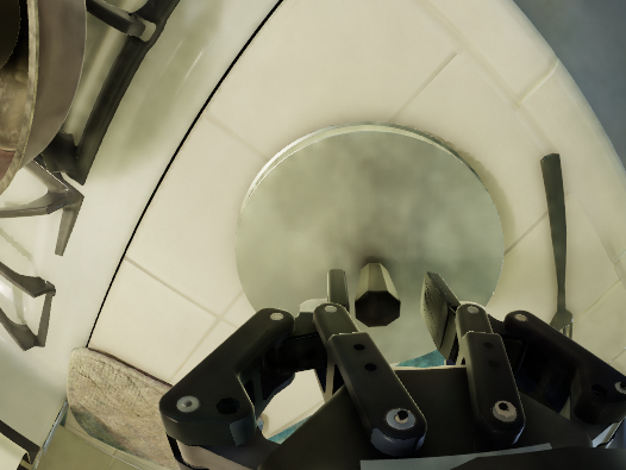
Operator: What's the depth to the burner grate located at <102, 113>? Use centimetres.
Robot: Looks like 17.5 cm.
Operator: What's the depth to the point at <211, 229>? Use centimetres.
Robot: Looks like 20.5 cm.
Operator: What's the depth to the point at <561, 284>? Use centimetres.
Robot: Looks like 21.1 cm.
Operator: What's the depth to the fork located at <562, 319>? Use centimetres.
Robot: Looks like 22.7 cm.
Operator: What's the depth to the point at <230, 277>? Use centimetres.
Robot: Looks like 22.1 cm.
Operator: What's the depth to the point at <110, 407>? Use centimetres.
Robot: Looks like 30.4 cm.
